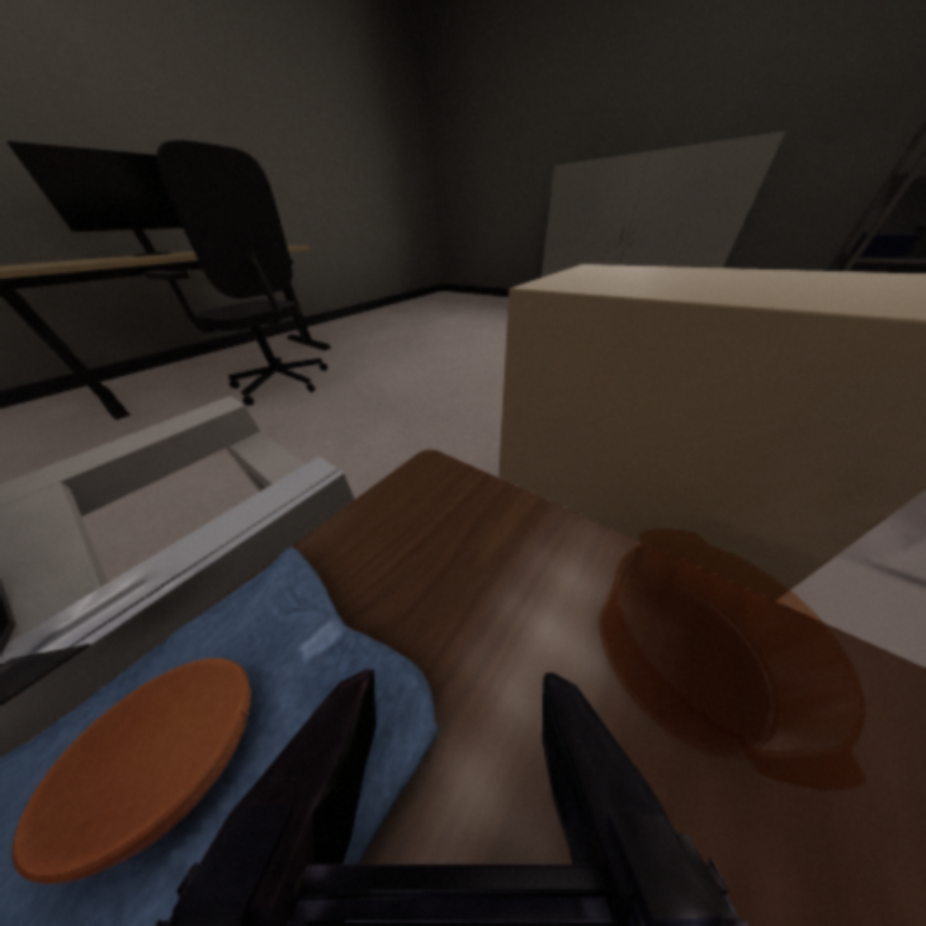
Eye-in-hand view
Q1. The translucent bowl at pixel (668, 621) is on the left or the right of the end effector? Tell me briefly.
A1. Right for the translucent bowl at pixel (668, 621).

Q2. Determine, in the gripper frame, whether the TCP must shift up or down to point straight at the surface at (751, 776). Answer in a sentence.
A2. You'd move down.

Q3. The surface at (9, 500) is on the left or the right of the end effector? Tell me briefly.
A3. Left for the surface at (9, 500).

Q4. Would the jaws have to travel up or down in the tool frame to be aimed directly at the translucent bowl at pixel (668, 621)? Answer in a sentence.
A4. Move the gripper down.

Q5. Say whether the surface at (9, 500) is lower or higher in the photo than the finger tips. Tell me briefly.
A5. The surface at (9, 500) is higher in the photo.

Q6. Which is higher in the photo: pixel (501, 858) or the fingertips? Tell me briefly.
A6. The fingertips are higher in the photo.

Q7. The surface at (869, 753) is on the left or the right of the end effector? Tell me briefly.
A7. Right for the surface at (869, 753).

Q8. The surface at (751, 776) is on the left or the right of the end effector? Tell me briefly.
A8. Right for the surface at (751, 776).

